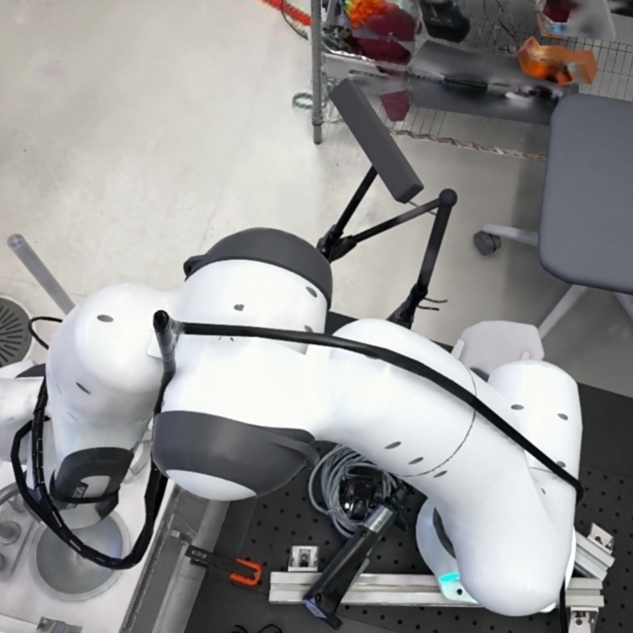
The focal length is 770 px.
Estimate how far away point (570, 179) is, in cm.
167.2
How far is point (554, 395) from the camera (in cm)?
77.0
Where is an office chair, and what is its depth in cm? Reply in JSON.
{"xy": [617, 191], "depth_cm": 166.5}
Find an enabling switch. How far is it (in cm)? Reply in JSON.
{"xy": [355, 550], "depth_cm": 103.4}
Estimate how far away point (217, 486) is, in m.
0.546
